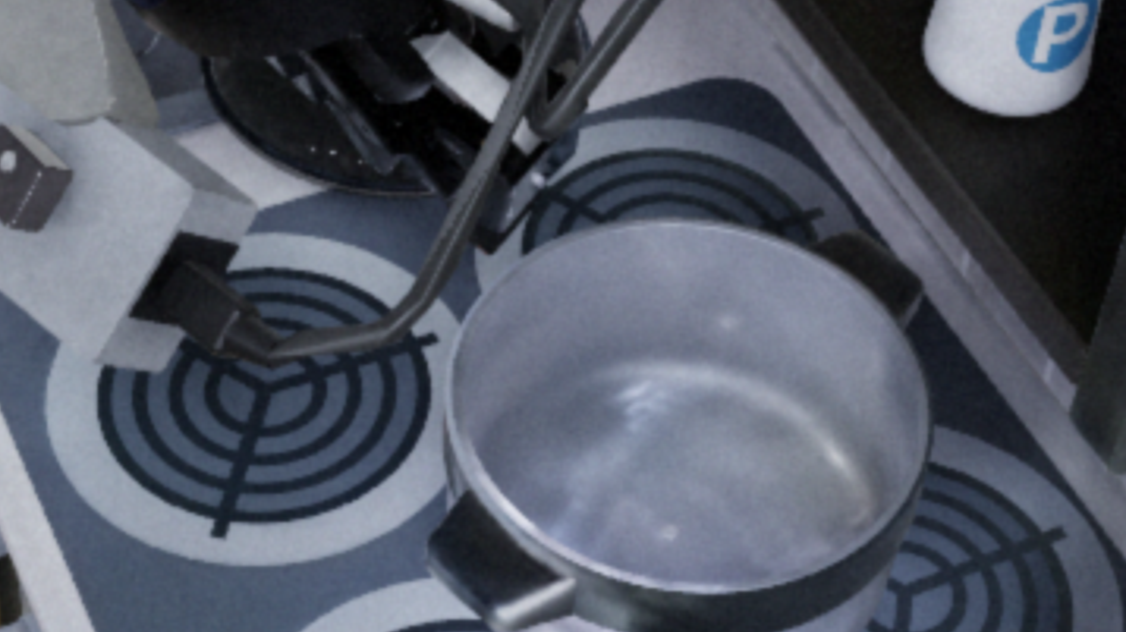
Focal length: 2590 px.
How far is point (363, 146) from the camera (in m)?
0.659
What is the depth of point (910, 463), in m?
0.647
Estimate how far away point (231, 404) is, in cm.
71.1
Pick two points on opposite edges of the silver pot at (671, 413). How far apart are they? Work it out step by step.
Actual size ~ 11.8 cm
Edge pixels: (443, 445), (921, 485)
Apparent size = sqrt((921 - 443)**2 + (485 - 445)**2) = 480 px
